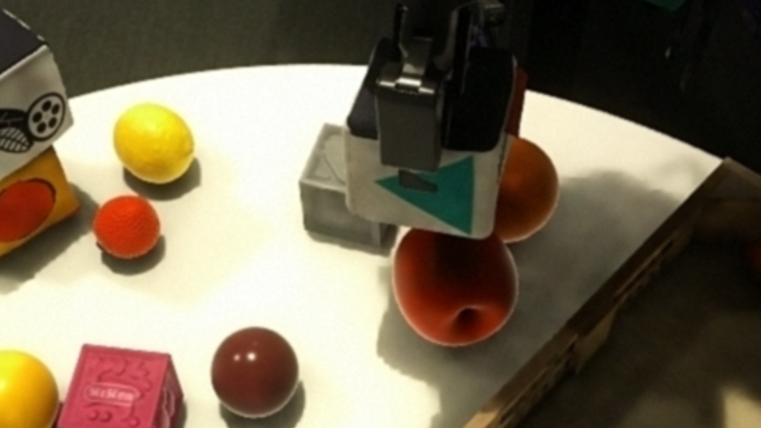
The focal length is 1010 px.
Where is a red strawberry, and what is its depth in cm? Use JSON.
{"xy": [134, 226], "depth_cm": 66.4}
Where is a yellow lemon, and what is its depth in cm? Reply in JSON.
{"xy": [153, 145], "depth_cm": 69.9}
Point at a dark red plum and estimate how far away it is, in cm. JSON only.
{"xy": [249, 386], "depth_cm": 57.9}
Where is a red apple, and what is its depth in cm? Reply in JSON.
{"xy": [427, 285], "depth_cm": 58.7}
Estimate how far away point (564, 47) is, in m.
1.079
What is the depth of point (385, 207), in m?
0.540
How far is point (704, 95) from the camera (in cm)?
171.6
